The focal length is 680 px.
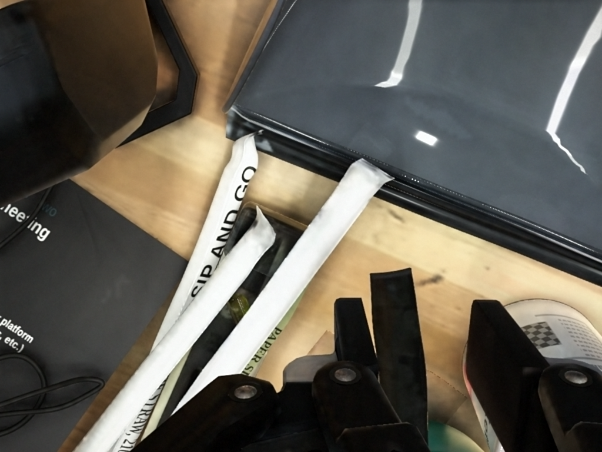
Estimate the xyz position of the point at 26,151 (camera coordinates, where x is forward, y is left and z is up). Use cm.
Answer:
(18.4, 7.5, 2.0)

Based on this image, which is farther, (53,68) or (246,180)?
(246,180)

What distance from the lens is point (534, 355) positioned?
0.450 feet

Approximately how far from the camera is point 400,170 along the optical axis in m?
0.334

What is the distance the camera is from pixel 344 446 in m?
0.098

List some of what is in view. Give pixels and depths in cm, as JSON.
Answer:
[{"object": "white paper wrapped straw", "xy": [261, 334], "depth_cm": 33.9}, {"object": "printed straw", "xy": [243, 158], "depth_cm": 32.7}]

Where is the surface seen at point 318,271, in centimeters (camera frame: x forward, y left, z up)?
(35.7, -0.9, -2.4)

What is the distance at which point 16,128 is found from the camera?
0.177m

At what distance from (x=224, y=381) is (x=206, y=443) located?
0.061ft

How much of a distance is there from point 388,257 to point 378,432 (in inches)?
10.12

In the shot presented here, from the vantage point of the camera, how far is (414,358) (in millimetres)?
292

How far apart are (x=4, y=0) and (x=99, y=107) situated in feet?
0.544

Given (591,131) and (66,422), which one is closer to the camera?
(591,131)

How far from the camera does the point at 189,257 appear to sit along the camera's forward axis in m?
0.358

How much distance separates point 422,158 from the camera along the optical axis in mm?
330

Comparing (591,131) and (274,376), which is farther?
(274,376)

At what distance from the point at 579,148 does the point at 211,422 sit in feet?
0.879

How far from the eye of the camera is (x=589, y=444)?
0.319 ft
